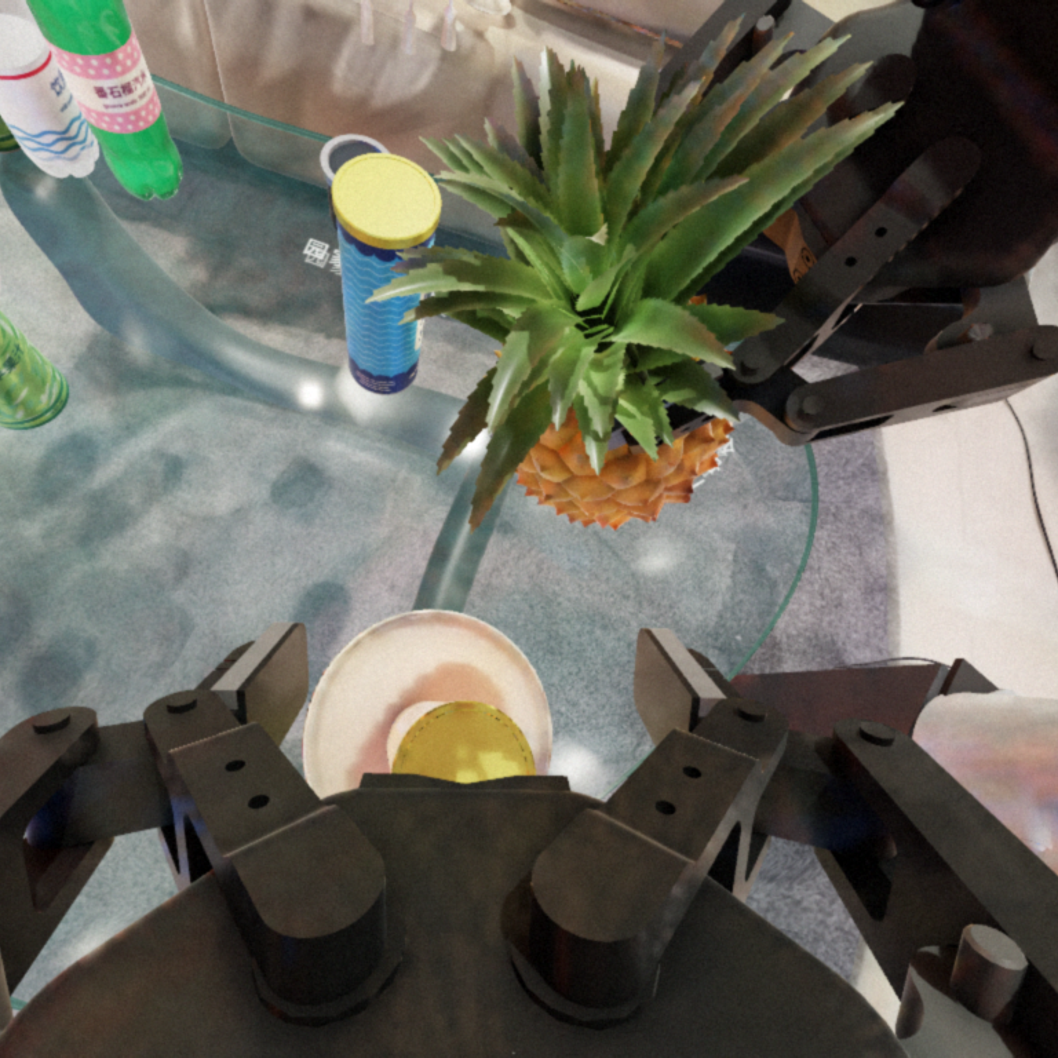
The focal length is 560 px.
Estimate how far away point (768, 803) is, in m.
0.096
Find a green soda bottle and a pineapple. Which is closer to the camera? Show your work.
Green soda bottle: pixel (143, 153), depth ≈ 50.3 cm
Pineapple: pixel (569, 210), depth ≈ 11.7 cm
Depths: 11.7 < 50.3
Closer to the camera: pineapple
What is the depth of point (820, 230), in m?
0.146
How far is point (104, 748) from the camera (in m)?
0.094
